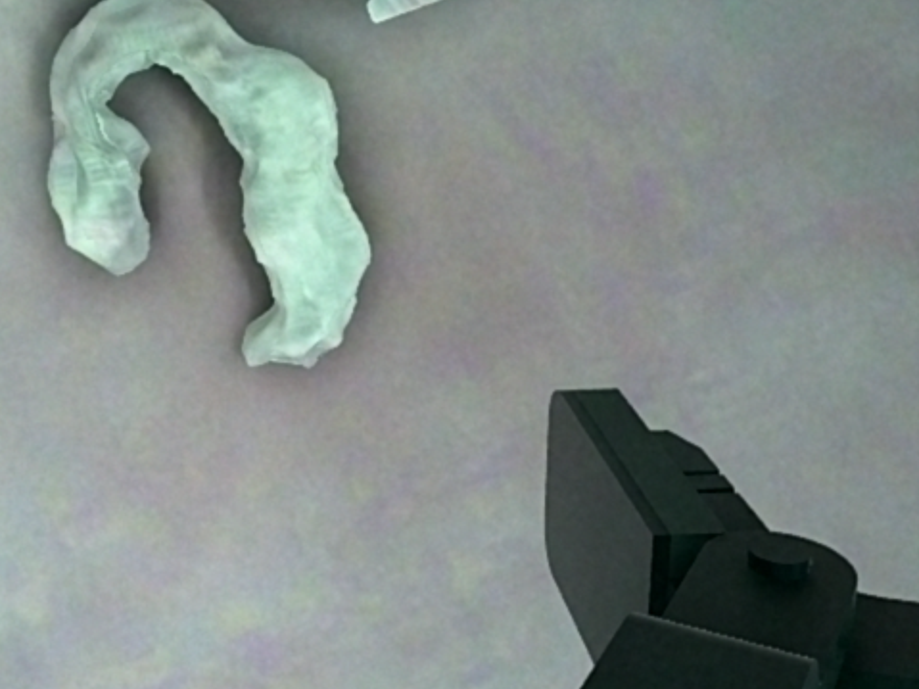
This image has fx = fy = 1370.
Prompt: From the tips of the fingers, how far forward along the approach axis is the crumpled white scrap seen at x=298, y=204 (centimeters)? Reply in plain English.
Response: In the pointing direction, the distance still to close between the jaws and the crumpled white scrap seen at x=298, y=204 is 6.6cm.

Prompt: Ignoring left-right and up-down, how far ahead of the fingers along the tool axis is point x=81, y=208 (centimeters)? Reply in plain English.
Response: Along the gripper's pointing direction, point x=81, y=208 lies ahead of the fingertips by 7.3cm.

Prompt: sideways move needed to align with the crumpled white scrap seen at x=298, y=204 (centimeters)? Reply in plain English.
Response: Measured left/right from the fingertips, the crumpled white scrap seen at x=298, y=204 sits 1.1cm to the right.

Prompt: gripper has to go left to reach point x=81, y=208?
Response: Yes.

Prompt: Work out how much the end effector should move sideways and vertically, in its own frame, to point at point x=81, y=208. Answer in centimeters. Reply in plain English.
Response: In the gripper's frame, pointing the fingers straight at point x=81, y=208 calls for a shift of 2.3cm to the left and 1.3cm up.

